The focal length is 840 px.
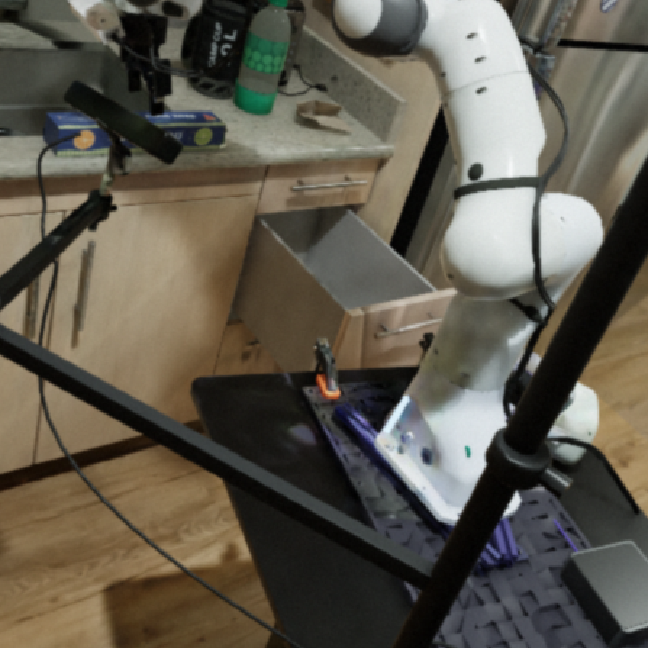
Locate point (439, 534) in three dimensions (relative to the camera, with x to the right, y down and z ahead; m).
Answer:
(0.150, 0.269, 1.090)

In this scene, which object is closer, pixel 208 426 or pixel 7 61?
pixel 208 426

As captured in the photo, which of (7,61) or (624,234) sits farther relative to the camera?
(7,61)

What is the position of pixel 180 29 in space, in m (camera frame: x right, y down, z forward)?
(-0.348, -0.716, 2.033)

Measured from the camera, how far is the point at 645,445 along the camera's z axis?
2.662m

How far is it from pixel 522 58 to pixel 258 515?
2.077 ft

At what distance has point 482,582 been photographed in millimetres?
1047

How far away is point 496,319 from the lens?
3.384 ft

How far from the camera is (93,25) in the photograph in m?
1.260

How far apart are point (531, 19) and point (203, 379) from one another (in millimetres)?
966

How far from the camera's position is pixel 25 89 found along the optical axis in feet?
5.935

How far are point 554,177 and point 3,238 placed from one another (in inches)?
49.27

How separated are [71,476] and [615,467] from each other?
1.562 m

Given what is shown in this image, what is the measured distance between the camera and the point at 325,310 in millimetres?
1660

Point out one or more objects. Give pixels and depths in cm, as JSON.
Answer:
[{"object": "plastic bottle", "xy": [255, 99], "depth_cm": 172.2}, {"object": "small computer", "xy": [619, 609], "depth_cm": 102.1}]

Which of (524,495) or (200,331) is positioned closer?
(524,495)

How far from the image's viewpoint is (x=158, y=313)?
1.779 metres

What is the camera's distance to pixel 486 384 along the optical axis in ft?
3.490
